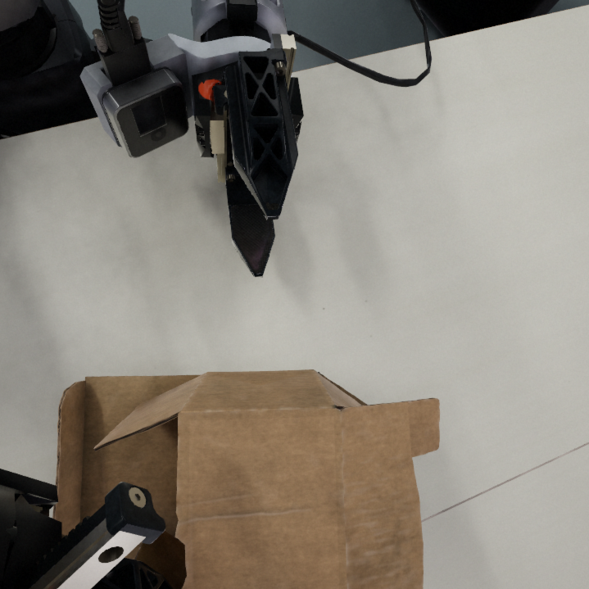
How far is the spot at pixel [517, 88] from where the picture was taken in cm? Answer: 36.4 centimetres
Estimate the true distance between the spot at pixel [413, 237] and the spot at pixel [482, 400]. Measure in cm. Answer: 15.0 centimetres
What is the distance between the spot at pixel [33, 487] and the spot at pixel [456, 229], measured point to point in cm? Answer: 33.7 centimetres
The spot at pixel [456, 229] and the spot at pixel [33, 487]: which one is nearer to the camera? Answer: The spot at pixel [33, 487]
